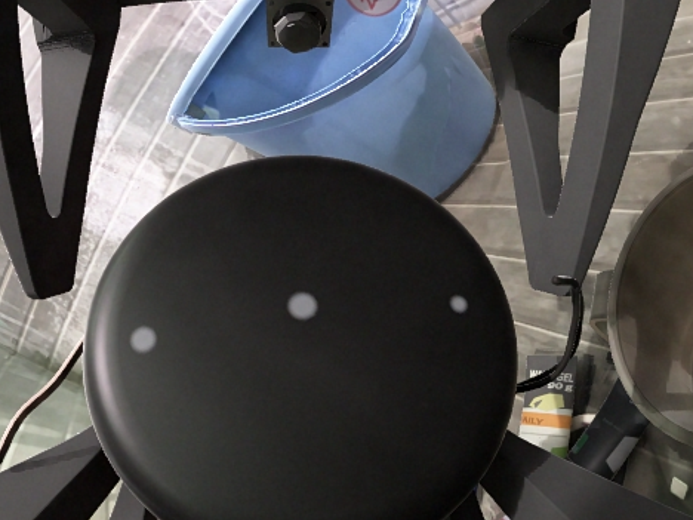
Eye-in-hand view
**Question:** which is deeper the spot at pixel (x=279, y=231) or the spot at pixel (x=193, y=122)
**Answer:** the spot at pixel (x=193, y=122)

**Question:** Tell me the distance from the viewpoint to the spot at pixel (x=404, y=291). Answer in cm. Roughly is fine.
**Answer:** approx. 6 centimeters

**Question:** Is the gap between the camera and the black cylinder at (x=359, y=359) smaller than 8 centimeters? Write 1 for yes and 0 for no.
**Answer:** 1

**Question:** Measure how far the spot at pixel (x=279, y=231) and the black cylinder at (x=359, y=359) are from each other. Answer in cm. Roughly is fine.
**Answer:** approx. 2 centimeters

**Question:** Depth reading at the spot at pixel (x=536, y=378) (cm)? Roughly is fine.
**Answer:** approx. 8 centimeters

